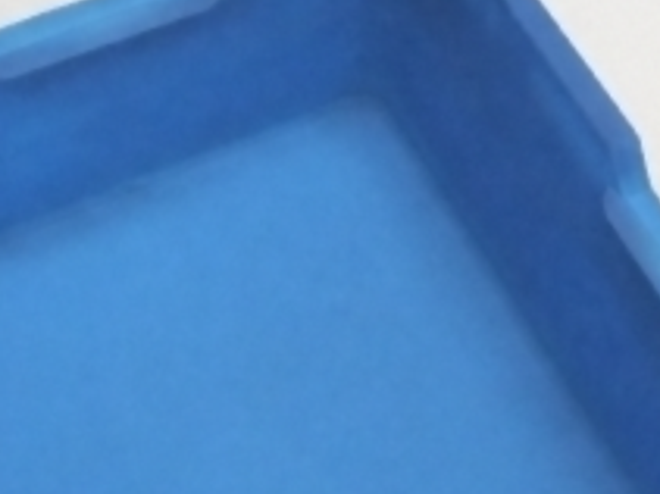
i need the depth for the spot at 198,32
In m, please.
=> 0.517 m
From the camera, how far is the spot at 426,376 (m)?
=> 0.526 m
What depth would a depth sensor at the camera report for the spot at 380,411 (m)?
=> 0.519 m
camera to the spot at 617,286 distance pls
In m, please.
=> 0.495 m
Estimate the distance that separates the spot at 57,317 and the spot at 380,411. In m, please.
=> 0.102 m
